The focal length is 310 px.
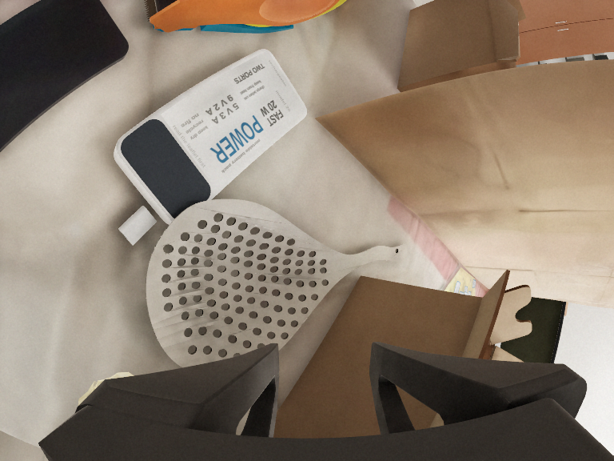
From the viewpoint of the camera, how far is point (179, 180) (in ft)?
0.573

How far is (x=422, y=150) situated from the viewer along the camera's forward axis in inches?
10.34

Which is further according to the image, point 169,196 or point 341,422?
point 341,422

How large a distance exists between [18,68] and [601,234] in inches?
22.11

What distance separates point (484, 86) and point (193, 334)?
0.861ft

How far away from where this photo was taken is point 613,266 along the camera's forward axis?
281 mm

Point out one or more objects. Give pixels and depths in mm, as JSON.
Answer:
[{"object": "light grey slotted strainer", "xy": [340, 264], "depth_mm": 287}, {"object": "white power bank", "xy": [253, 117], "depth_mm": 207}]

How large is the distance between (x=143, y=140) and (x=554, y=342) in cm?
152.8

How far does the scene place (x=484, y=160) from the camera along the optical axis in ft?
0.793

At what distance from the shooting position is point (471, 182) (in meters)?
0.280

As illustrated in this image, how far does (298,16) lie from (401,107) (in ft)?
0.399

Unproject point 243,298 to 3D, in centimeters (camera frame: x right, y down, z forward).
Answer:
(-5.0, 5.3, 23.0)

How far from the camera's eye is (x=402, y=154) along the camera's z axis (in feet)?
0.916

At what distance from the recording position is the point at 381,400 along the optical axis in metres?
0.086

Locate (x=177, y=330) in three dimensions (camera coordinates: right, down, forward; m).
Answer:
(-0.085, 0.066, 0.180)

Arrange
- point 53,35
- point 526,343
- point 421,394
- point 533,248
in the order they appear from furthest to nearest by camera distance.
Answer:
point 526,343
point 533,248
point 53,35
point 421,394

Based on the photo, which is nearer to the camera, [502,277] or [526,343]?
[502,277]

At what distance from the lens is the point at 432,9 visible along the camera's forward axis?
1.219 feet
